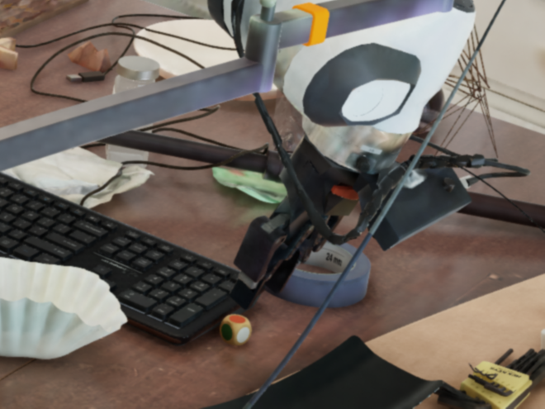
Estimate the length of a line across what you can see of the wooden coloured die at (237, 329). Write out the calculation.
Real span ≈ 2.9 cm
Endpoints: (219, 329), (251, 329)
Apparent span = 251 - 219 = 32 px
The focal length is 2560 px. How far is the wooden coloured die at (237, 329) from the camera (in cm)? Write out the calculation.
Depth = focal length * real span / apparent span = 2560 * 2.9 / 32 = 232.0 cm
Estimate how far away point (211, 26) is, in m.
3.01
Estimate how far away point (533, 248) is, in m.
2.59
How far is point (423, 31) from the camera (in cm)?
207.6
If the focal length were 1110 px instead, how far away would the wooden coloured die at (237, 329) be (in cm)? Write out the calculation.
Depth = focal length * real span / apparent span = 1110 * 2.9 / 32 = 100.6 cm
